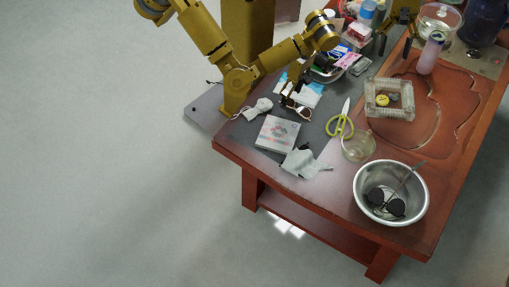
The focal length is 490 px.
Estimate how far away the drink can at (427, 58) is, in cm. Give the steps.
True size ≈ 17.6 cm
Edges: (420, 74), (440, 31)
Size in the image = √((440 − 420)² + (74 − 31)²) = 47 px
Depth = focal length × true size ÷ size in the image = 490 × 17.6 ÷ 47 = 183.5 cm
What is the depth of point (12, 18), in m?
2.74
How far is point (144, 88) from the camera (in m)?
2.47
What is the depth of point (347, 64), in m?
1.71
